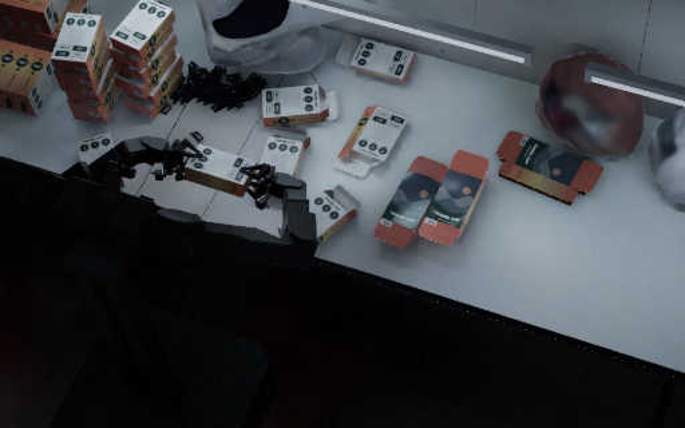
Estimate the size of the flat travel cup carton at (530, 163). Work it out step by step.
Real span ≈ 32.9 cm
Opposite edges: (497, 150), (592, 188)
Span in pixels = √((592 - 497)² + (188 - 150)²) = 102 px
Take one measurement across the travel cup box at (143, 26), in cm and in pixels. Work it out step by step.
Real span ≈ 20.5 cm
Opposite edges: (123, 51), (163, 3)
Span in pixels = √((163 - 123)² + (51 - 3)²) = 62 px
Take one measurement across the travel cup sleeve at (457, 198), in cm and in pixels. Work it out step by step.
Real span ≈ 12.4 cm
Opposite edges: (438, 190), (474, 207)
Span in pixels = √((474 - 438)² + (207 - 190)²) = 40 px
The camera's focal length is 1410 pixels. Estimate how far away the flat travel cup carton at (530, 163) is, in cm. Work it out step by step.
Distance = focal length × real span / span in pixels = 1410 × 32.9 / 102 = 454.8 cm
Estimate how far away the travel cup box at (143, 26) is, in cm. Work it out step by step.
Distance = focal length × real span / span in pixels = 1410 × 20.5 / 62 = 466.2 cm
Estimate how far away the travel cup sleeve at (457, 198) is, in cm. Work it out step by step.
Distance = focal length × real span / span in pixels = 1410 × 12.4 / 40 = 437.1 cm
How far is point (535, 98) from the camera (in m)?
4.645
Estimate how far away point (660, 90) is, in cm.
377.7
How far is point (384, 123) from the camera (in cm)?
459.4
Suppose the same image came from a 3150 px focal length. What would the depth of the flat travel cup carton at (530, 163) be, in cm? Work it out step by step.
Distance = focal length × real span / span in pixels = 3150 × 32.9 / 102 = 1016.0 cm
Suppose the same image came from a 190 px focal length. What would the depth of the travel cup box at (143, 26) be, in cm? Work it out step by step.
Distance = focal length × real span / span in pixels = 190 × 20.5 / 62 = 62.8 cm
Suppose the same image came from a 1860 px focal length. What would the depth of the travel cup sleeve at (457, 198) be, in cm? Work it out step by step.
Distance = focal length × real span / span in pixels = 1860 × 12.4 / 40 = 576.6 cm
